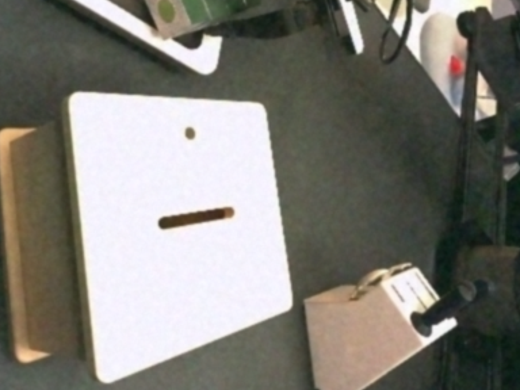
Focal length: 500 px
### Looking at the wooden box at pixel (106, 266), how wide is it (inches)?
7 inches

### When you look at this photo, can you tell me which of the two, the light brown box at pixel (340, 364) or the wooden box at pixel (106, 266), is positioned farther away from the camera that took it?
the light brown box

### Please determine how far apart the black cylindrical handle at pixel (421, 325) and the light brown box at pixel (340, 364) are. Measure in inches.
4 inches

